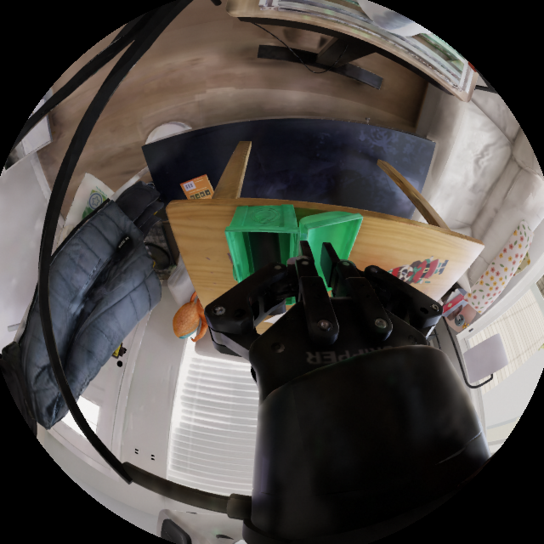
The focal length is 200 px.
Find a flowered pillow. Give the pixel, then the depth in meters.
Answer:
(488, 293), 0.738 meters

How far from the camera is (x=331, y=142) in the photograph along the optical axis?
0.594 metres

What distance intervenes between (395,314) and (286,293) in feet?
0.244

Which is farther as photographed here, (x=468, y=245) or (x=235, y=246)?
(x=468, y=245)

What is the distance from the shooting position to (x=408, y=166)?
611 mm

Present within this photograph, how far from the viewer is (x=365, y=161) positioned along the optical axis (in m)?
0.635

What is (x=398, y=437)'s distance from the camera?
2.2 cm

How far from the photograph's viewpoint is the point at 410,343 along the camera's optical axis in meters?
0.069

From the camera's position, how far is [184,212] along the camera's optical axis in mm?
242

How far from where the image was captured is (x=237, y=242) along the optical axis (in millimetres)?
233

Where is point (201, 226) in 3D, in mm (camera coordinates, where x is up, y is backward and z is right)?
(64, -262, -98)

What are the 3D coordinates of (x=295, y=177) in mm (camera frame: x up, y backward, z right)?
(372, -716, 92)

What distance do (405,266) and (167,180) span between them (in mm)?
892

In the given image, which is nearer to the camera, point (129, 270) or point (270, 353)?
point (270, 353)

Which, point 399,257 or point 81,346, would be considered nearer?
point 399,257

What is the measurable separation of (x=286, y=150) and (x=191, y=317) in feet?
3.520

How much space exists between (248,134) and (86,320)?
0.771m

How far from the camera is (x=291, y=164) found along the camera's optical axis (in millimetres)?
675
